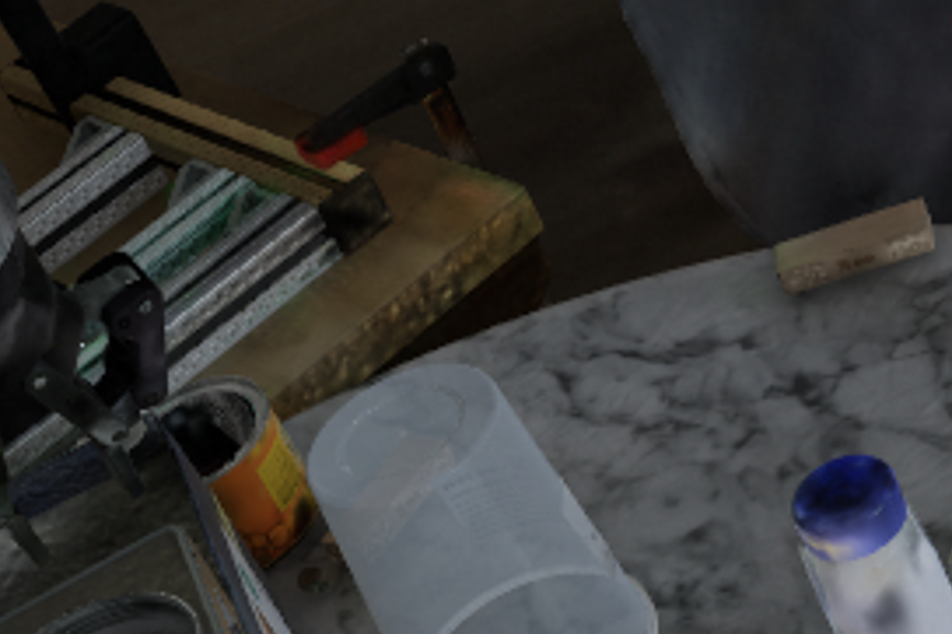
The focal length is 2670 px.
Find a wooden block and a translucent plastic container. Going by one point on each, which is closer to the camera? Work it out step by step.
Wooden block: at (887, 232), depth ≈ 127.7 cm
Translucent plastic container: at (544, 593), depth ≈ 109.3 cm
Compare the depths: 109.3 < 127.7
Answer: translucent plastic container
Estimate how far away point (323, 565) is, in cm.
127.6
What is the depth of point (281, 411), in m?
1.461
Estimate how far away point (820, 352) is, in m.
1.256
